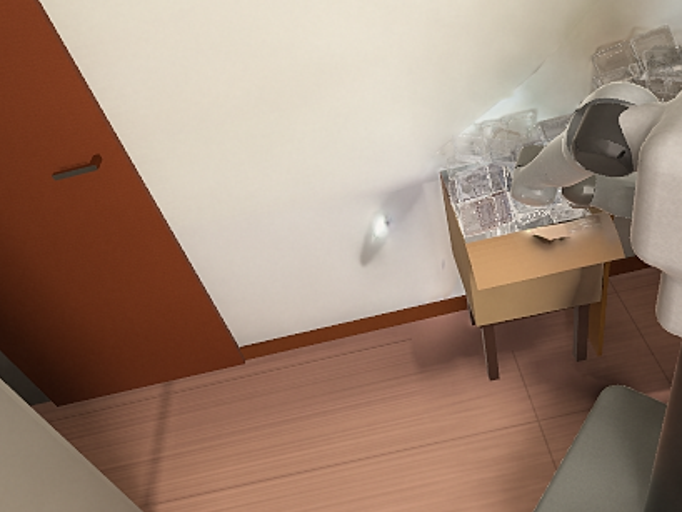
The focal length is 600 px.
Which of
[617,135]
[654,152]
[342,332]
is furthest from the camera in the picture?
[342,332]

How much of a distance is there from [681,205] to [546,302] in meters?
1.108

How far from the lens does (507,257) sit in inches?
62.50

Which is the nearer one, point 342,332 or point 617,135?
point 617,135

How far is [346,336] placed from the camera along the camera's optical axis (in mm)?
2413

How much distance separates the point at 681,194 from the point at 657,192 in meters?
0.028

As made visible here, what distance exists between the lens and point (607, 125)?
0.817 m

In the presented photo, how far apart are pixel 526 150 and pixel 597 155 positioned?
367 millimetres

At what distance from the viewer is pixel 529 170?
1113 mm

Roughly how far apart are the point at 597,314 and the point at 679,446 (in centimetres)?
86.2

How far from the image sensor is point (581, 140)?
0.840 metres

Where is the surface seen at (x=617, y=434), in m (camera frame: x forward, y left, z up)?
(1.604, -0.755, -0.483)

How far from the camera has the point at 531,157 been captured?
3.864ft

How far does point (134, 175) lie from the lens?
1.816 meters

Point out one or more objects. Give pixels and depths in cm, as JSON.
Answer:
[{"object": "brown cardboard box", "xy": [559, 279], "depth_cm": 174.8}]

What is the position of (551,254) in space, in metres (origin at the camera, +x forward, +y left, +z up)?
(1.567, -0.561, 0.006)

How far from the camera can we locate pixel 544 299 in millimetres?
1804

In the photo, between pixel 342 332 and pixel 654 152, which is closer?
pixel 654 152
